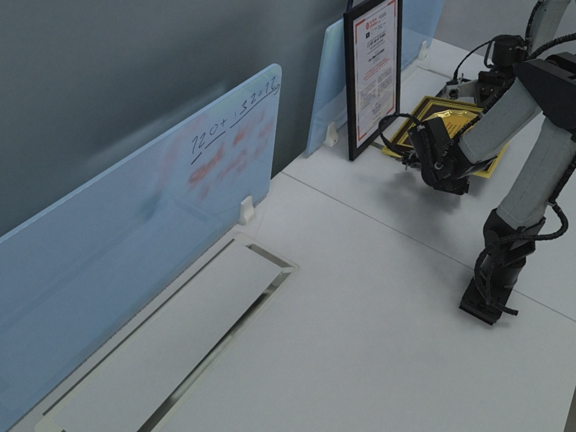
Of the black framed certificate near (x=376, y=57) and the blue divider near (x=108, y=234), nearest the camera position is the blue divider.
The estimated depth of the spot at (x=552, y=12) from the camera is 126 cm.
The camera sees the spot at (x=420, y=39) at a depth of 155 cm.
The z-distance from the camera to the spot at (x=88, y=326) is 76 cm.
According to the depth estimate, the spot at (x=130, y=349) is 82 cm from the camera.
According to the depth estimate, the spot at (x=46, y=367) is 72 cm from the camera.
